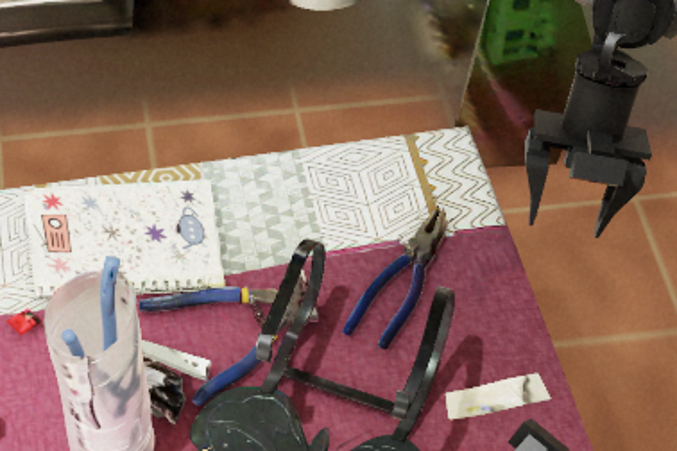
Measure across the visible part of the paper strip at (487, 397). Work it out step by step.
Real size ≈ 10.9 cm
Edges: (448, 407), (544, 385)
Apparent size = √((544 - 448)² + (407 - 385)²) = 98 px
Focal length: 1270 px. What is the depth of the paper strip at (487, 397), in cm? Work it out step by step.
Depth = focal length × real size / apparent size = 1270 × 10.9 / 98 = 141.3 cm
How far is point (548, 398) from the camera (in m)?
1.368
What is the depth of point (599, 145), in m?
1.104
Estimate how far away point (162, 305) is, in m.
1.425
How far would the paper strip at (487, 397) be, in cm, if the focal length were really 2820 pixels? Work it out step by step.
Depth = focal length × real size / apparent size = 2820 × 10.9 / 98 = 313.7 cm
